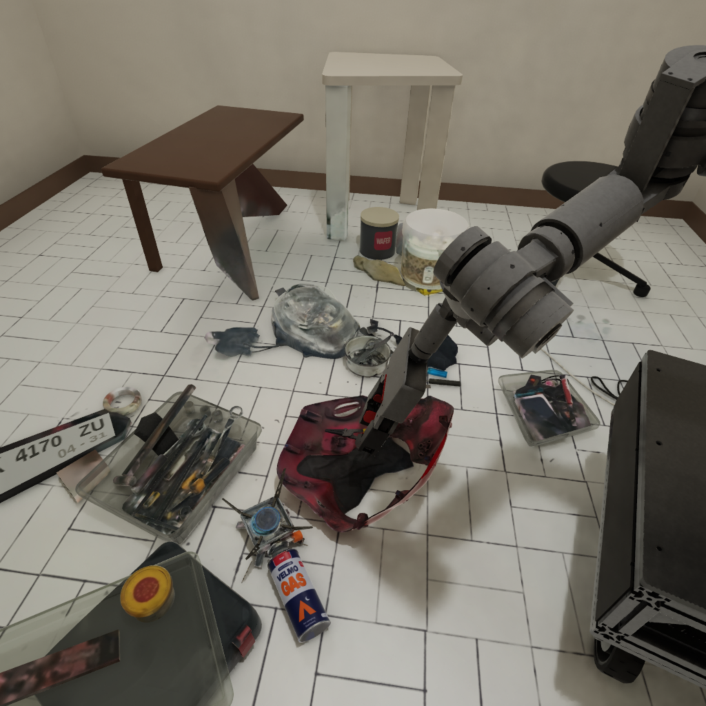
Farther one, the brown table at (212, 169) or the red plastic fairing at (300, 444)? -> The brown table
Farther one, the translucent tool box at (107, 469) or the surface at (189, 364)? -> The surface at (189, 364)
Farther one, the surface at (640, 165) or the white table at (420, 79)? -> The white table at (420, 79)
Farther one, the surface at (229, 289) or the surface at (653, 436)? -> The surface at (229, 289)
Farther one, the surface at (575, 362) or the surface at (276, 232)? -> The surface at (276, 232)
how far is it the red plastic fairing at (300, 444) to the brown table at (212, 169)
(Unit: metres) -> About 0.97 meters
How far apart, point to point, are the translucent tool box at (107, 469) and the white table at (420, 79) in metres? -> About 1.64 meters
